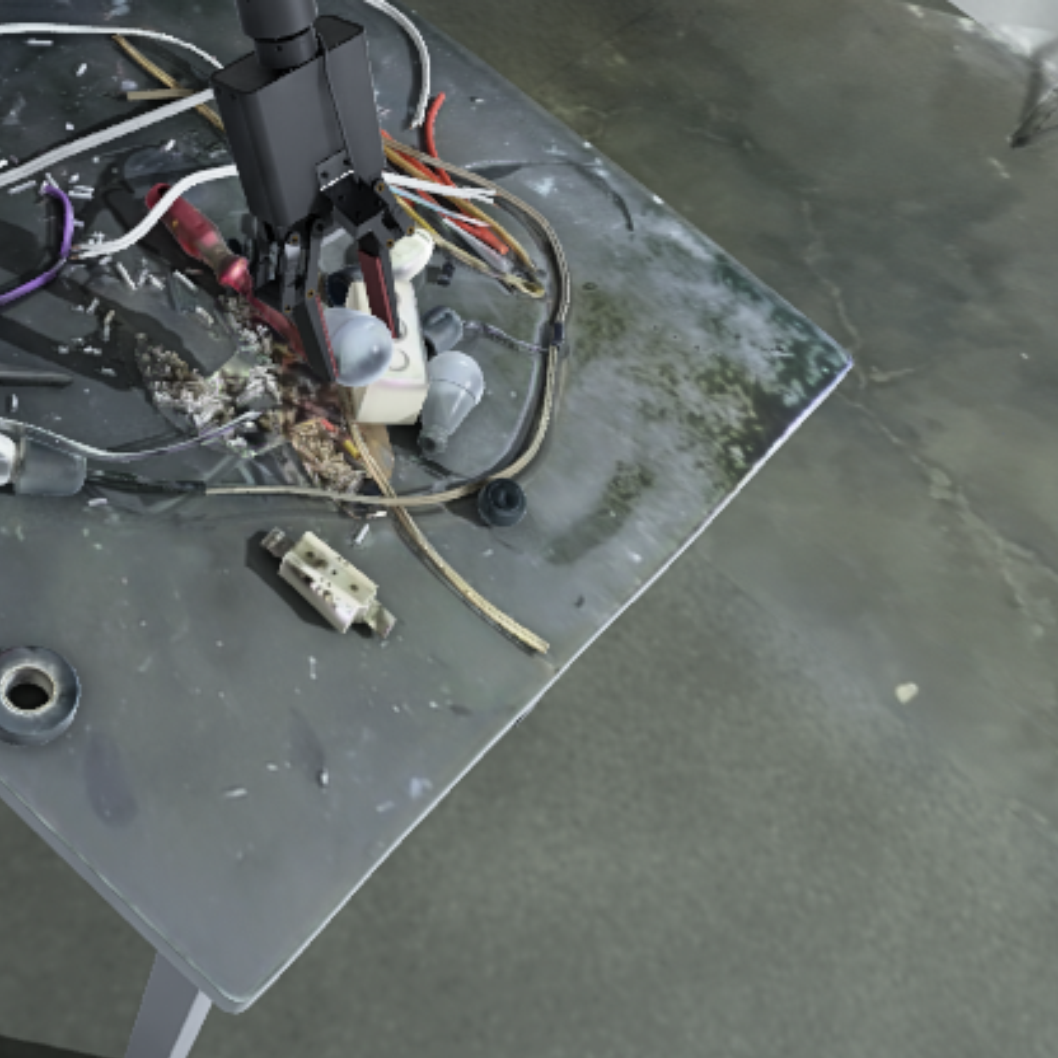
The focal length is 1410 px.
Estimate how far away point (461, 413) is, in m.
1.101
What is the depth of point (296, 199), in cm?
88.1
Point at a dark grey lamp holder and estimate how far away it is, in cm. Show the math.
Position in the image: (47, 474)
Endpoints: (18, 464), (136, 475)
Size in the image = √((136 − 18)² + (475 − 464)²) = 119 px
Real size ≈ 8.3 cm
Depth = focal length × real size ÷ size in the image = 1410 × 8.3 ÷ 119 = 98.3 cm
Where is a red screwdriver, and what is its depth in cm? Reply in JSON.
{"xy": [227, 270], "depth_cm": 112.1}
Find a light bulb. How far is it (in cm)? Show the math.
Position in the image: (362, 336)
Endpoints: (354, 310), (369, 383)
Size in the image = √((369 − 354)² + (383 − 310)²) = 75 px
Real size ≈ 5.2 cm
Depth = focal length × real size ÷ size in the image = 1410 × 5.2 ÷ 75 = 97.8 cm
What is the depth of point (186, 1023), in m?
1.145
